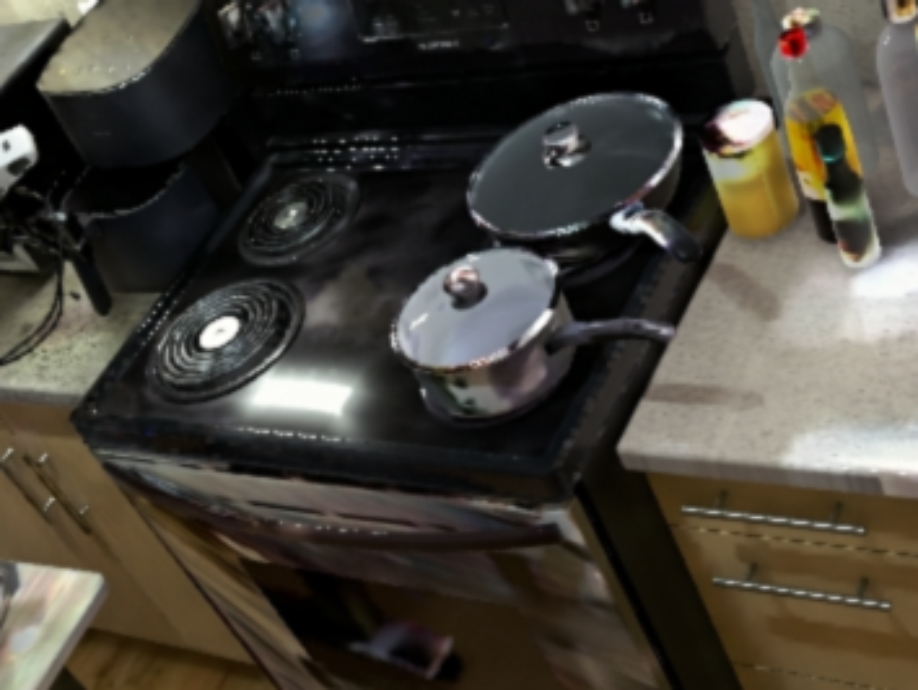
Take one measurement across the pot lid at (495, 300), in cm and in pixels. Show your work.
Actual span: about 20.0 cm
Opposite edges: (394, 351), (559, 268)
Span in pixels = sqrt((559 - 394)^2 + (351 - 268)^2) = 185 px
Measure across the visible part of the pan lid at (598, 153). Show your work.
Actual span: about 26.5 cm
Opposite edges: (472, 217), (676, 115)
Span in pixels = sqrt((676 - 472)^2 + (217 - 115)^2) = 228 px
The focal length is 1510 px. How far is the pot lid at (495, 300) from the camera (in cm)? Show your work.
Distance = focal length * actual span / span in pixels = 1510 * 20.0 / 185 = 163.2 cm
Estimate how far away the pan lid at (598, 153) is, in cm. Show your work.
Distance = focal length * actual span / span in pixels = 1510 * 26.5 / 228 = 175.5 cm
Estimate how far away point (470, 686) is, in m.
2.041
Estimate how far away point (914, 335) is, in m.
1.549
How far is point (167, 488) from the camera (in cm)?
202.4
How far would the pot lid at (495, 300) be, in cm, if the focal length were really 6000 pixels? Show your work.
Distance = focal length * actual span / span in pixels = 6000 * 20.0 / 185 = 648.6 cm
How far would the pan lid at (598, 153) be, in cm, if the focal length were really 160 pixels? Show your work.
Distance = focal length * actual span / span in pixels = 160 * 26.5 / 228 = 18.6 cm
